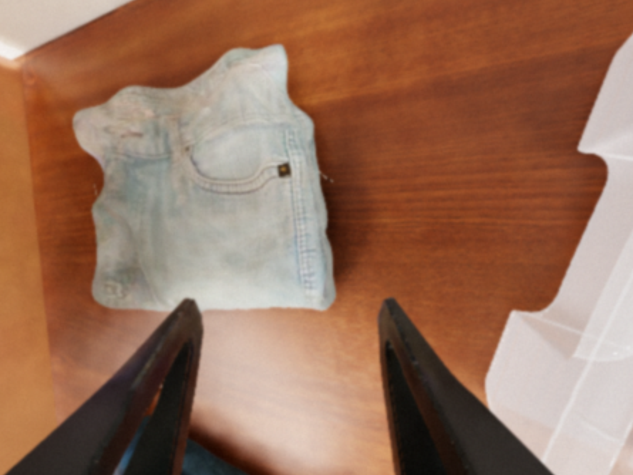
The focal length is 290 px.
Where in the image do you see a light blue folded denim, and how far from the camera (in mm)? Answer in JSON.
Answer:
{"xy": [189, 204], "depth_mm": 242}

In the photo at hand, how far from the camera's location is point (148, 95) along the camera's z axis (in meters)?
0.254

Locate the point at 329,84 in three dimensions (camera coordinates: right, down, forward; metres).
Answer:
(0.010, -0.120, 0.233)

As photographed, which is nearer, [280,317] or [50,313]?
[280,317]

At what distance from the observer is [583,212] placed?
7.22 inches

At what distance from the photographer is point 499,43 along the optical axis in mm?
194

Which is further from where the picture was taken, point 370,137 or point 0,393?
point 0,393

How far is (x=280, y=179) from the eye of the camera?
0.654 feet

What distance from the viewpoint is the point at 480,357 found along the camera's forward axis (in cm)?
20.5

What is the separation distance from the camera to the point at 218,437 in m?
0.289

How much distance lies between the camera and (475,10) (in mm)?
198

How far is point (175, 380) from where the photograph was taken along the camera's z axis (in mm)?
95

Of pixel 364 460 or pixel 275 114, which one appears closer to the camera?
pixel 275 114

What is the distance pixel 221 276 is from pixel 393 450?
169 mm

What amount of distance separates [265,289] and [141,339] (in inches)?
8.20

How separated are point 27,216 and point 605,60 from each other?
23.31 inches

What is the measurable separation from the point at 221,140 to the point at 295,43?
0.101 metres

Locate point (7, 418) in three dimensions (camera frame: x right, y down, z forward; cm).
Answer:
(-39.1, 23.0, 34.1)
